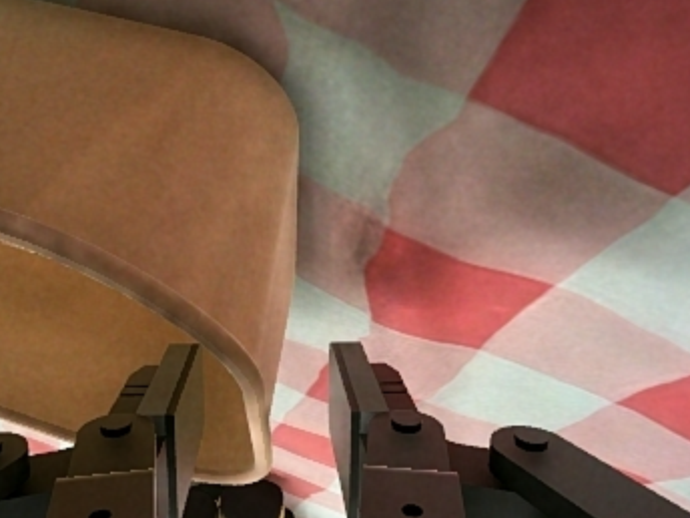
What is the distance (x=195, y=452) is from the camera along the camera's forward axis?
139mm

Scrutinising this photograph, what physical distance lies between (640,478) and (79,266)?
210 millimetres

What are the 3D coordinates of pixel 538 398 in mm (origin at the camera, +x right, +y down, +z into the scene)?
(56, 41, 204)

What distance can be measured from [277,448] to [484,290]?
0.627ft

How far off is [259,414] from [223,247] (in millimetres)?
32

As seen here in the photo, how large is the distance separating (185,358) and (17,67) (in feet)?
0.209

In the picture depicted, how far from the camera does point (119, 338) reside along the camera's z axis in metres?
0.191

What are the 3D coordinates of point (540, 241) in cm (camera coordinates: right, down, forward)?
(4.0, -0.4, 14.2)

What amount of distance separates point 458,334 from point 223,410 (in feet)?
0.217

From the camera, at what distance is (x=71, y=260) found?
3.31 inches

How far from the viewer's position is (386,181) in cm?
13.9

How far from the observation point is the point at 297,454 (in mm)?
320

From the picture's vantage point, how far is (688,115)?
10.6 cm

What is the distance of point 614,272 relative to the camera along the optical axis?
0.475ft

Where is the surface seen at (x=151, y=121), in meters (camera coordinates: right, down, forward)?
(-0.031, -0.022, 0.103)

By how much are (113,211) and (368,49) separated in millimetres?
51

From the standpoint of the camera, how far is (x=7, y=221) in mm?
83

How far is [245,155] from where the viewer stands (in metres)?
0.112
